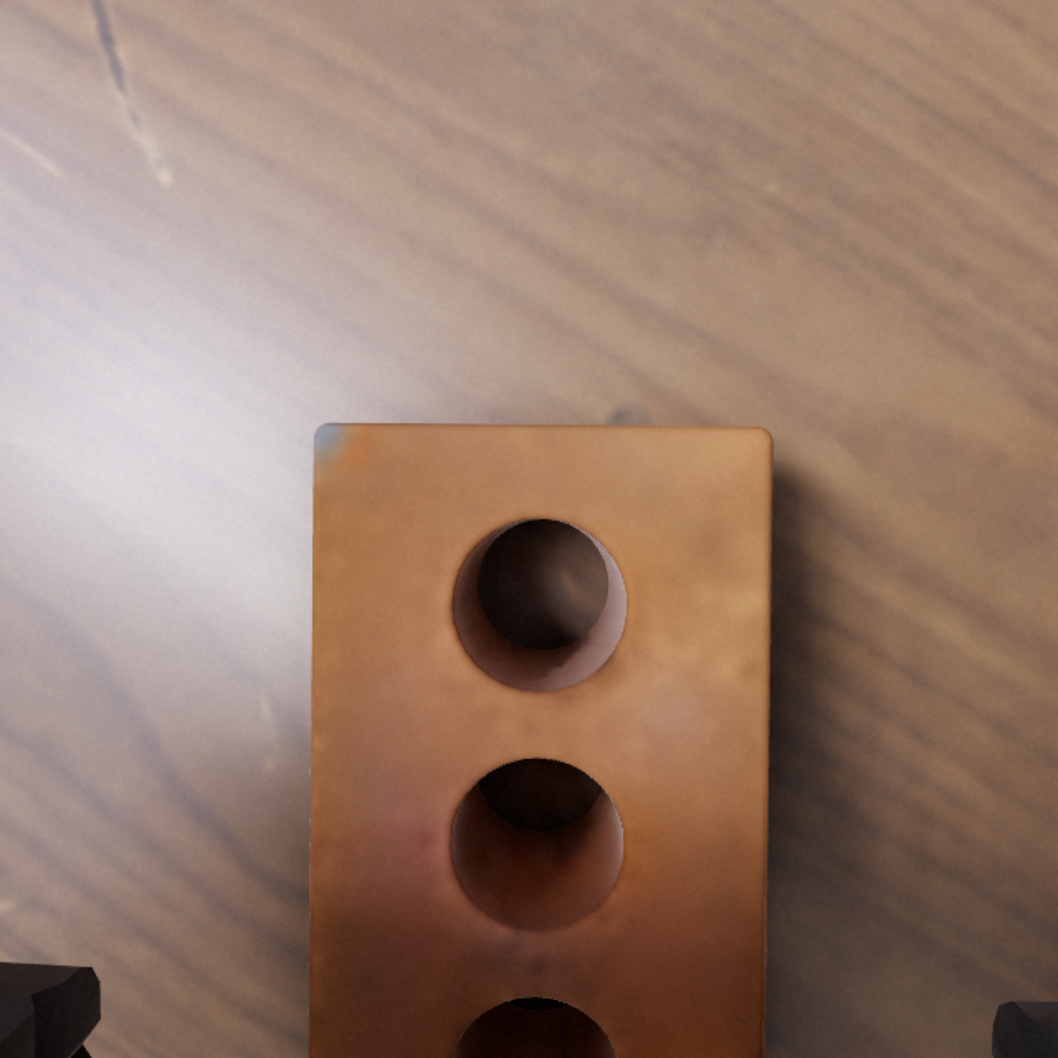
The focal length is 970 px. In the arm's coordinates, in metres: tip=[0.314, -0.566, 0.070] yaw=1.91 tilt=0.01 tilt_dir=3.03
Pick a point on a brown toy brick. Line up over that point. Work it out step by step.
Brown toy brick: pixel (660, 893)
Where the gripper would land: (545, 819)
Error right in the picture ≈ 0.014 m
Error up in the picture ≈ 0.004 m
Picture right, in the arm's axes = (cos(yaw), sin(yaw)) = (cos(1.91), sin(1.91)) = (-0.333, 0.943)
Picture up, in the arm's axes = (-sin(yaw), cos(yaw)) = (-0.943, -0.333)
Move = error right * picture right + error up * picture up = 0.014 * (-0.333, 0.943) + 0.004 * (-0.943, -0.333) = (-0.008, 0.012) m
Goal = tip + move = (0.314, -0.566) + (-0.008, 0.012) = (0.306, -0.554) m
Length of the move = sqrt((-0.008)^2 + 0.012^2) = 0.014 m
Lined up to begin with (within 0.02 m)? 0.014 < 0.02, so yes
